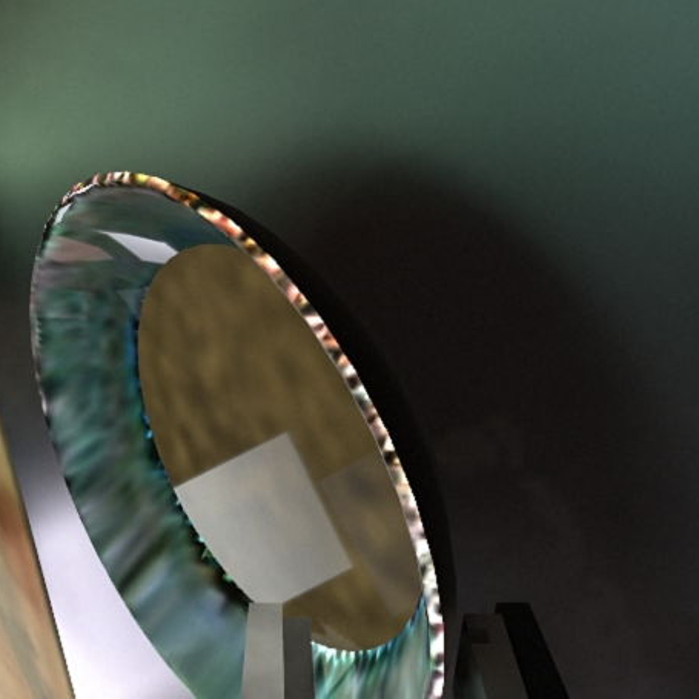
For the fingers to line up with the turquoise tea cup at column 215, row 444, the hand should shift 21 millimetres to the left.
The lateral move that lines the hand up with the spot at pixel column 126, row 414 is 37 millimetres to the left.
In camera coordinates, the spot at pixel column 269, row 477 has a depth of 121 millimetres.
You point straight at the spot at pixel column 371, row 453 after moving 1 millimetre to the left and 15 millimetres up.
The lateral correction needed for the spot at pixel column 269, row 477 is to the left.
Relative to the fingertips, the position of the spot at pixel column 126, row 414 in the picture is higher.
